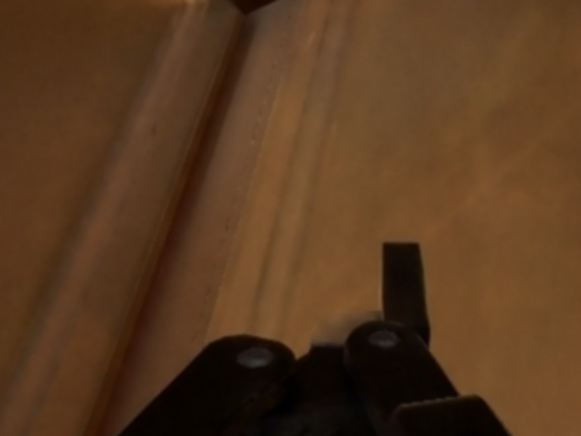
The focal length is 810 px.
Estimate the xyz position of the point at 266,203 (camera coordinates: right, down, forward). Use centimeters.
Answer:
(-1.4, -1.0, 52.1)

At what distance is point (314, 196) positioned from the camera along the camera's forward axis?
1.682 ft

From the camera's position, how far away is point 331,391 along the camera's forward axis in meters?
0.118

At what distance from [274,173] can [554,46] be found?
19.7cm

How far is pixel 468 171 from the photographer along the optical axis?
439 millimetres

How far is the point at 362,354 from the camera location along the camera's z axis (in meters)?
0.115

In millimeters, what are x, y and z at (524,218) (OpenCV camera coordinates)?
(117, 1, 394)

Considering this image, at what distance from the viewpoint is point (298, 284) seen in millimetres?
471

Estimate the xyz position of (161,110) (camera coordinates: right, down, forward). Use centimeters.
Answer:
(-9.4, -8.0, 61.3)

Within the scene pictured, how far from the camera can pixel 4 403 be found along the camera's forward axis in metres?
0.464

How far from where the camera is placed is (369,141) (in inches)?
20.22

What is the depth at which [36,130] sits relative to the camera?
529 millimetres

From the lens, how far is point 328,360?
0.409 ft

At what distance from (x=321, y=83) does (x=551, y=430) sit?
32.8cm
